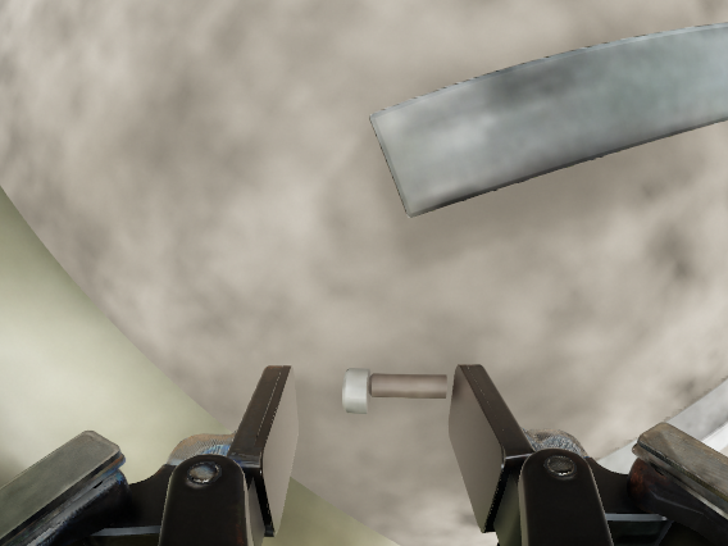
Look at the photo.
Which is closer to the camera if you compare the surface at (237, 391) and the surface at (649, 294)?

surface at (649, 294)

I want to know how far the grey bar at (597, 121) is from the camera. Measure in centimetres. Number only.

5.9

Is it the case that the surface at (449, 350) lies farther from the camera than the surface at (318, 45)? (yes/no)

yes

